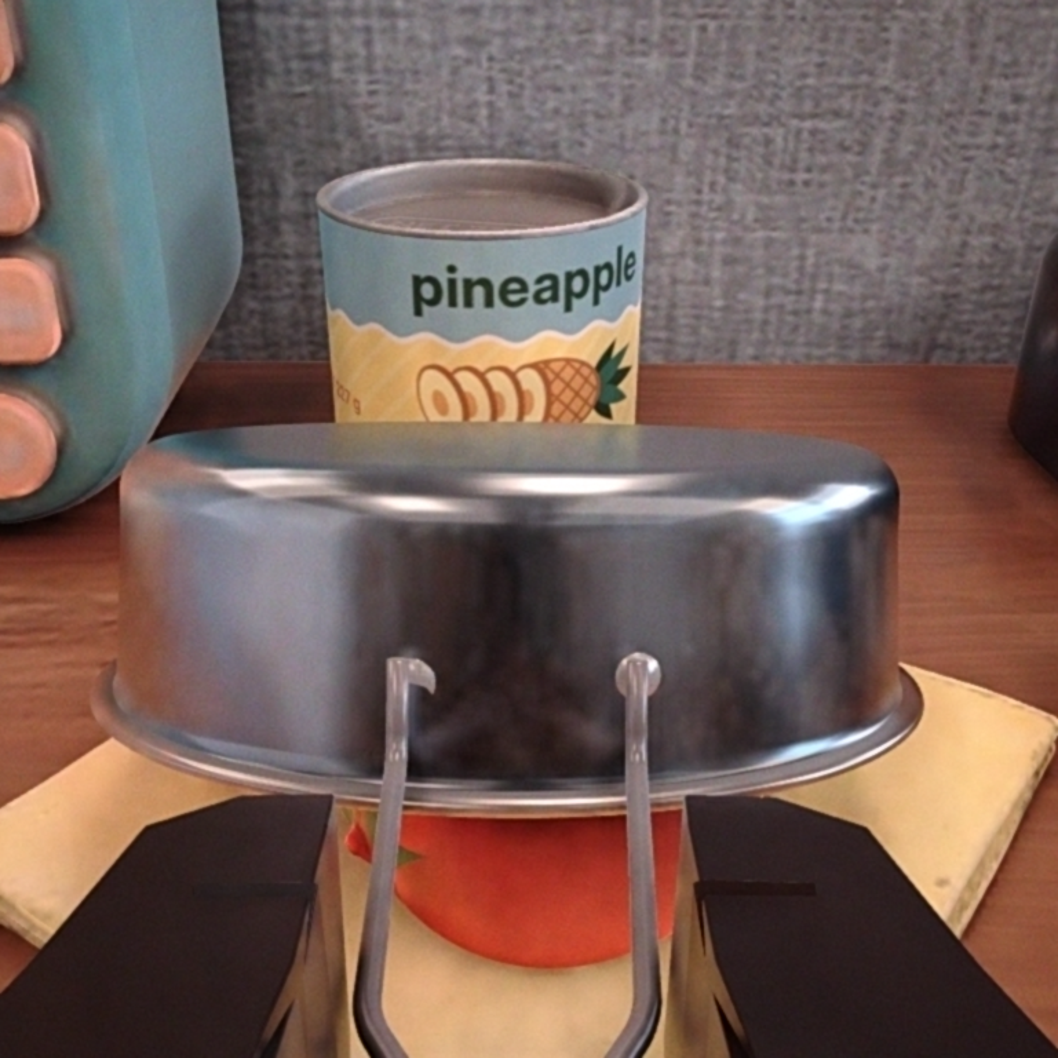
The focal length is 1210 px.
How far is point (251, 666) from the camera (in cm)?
11.0
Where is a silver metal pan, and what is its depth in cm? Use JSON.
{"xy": [408, 565], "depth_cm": 10.4}
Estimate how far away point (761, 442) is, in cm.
14.4
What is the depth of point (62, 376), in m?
0.215
